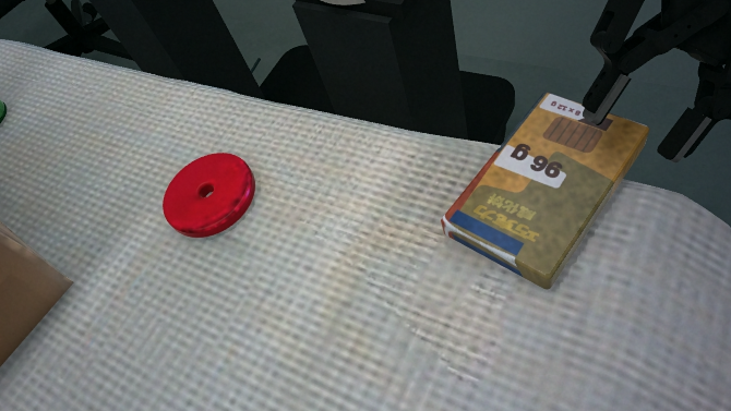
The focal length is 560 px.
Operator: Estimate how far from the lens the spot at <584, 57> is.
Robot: Roughly 149.4 centimetres.
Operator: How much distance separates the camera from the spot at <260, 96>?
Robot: Roughly 123.0 centimetres.
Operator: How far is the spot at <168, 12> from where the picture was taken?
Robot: Roughly 95.8 centimetres.
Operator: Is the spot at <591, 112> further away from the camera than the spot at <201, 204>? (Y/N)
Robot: N.
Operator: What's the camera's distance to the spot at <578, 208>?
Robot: Roughly 42.0 centimetres.
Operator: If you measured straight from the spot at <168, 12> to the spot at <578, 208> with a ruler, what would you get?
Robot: Roughly 81.1 centimetres.
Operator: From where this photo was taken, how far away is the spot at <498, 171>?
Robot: Roughly 45.4 centimetres.
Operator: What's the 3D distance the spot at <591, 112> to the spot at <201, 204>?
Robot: Roughly 34.3 centimetres.
